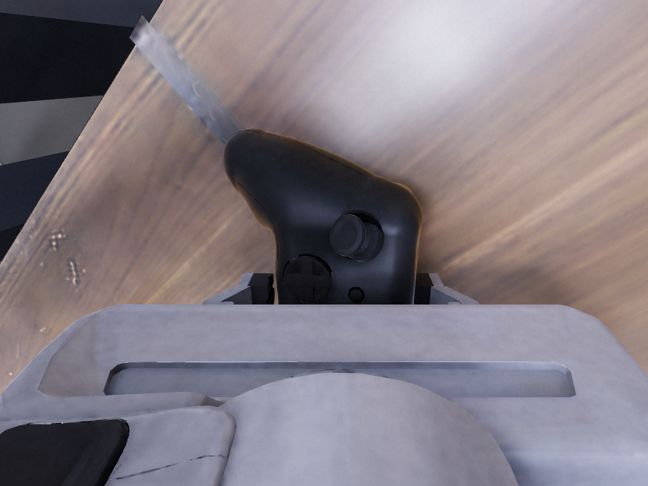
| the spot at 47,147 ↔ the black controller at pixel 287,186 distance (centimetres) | 160 |
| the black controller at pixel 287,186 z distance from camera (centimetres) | 18 |
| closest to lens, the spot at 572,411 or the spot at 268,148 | spot at 572,411 |
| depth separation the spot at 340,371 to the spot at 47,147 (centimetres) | 134 |
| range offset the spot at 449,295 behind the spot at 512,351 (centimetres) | 5 |
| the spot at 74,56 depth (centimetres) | 59 |
